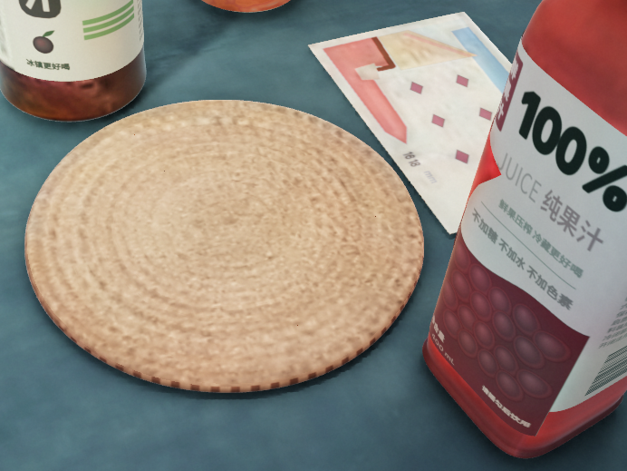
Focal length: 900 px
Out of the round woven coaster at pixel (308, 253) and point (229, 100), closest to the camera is the round woven coaster at pixel (308, 253).
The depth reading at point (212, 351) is 31.3 centimetres.
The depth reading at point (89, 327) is 31.6 centimetres.
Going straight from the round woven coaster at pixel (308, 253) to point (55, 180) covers 10.8 centimetres.
